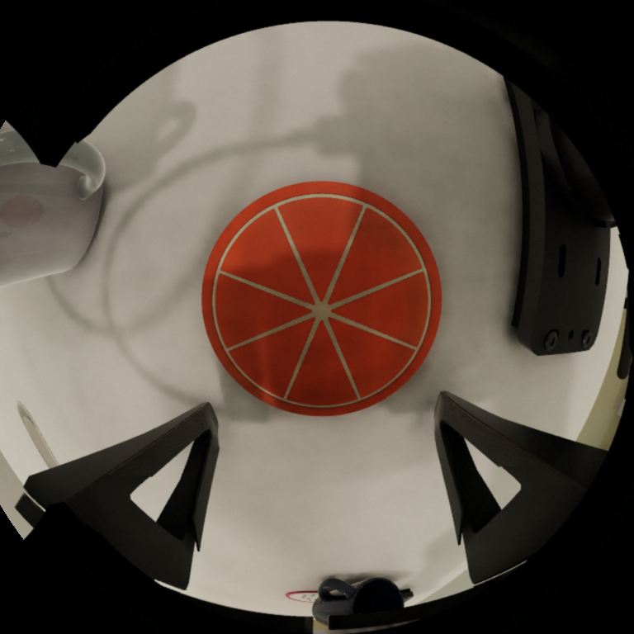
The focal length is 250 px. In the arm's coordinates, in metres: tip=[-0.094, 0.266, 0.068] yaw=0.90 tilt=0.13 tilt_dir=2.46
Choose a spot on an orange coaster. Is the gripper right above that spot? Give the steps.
Orange coaster: at (320, 323)
Going straight down, the gripper lands at: (322, 400)
Error right in the image ≈ 0.001 m
Error up in the image ≈ 0.035 m
Image right, in the arm's axes = (cos(yaw), sin(yaw)) = (cos(0.90), sin(0.90)) = (0.622, 0.783)
Image up, in the arm's axes = (-sin(yaw), cos(yaw)) = (-0.783, 0.622)
Move = error right × image right + error up × image up = 0.001 × (0.622, 0.783) + 0.035 × (-0.783, 0.622) = (-0.027, 0.023) m
Target = tip + move = (-0.094, 0.266) + (-0.027, 0.023) = (-0.121, 0.289) m
Length of the move = √((-0.027)² + 0.023²) = 0.035 m
Lined up (within 0.02 m)? 0.035 ≥ 0.02, so no
